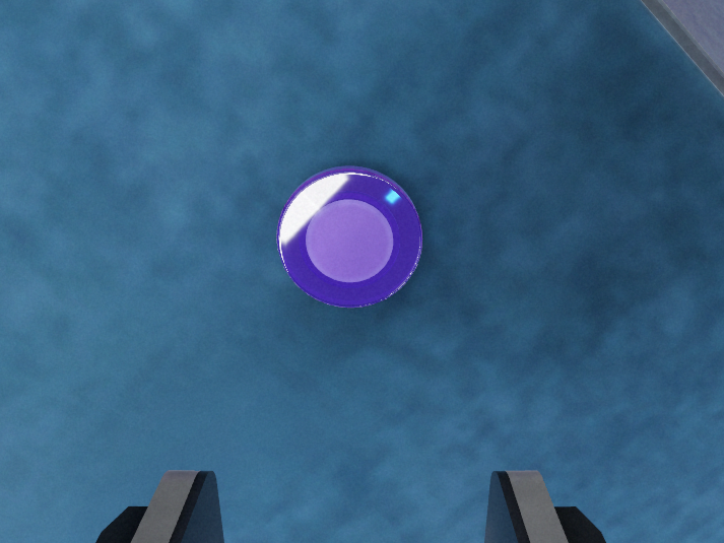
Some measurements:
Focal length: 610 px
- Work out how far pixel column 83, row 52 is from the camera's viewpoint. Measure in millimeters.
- Roughly 119 millimeters from the viewpoint.
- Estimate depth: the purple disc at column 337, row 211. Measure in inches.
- The purple disc at column 337, row 211 sits about 4.8 inches away.
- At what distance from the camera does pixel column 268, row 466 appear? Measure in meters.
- Roughly 0.154 meters.
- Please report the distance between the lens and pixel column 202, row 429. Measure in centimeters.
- Approximately 15.1 centimeters.
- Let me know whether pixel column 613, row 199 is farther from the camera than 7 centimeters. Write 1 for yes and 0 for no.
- 1
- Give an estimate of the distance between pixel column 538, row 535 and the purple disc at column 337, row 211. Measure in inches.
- About 2.7 inches apart.
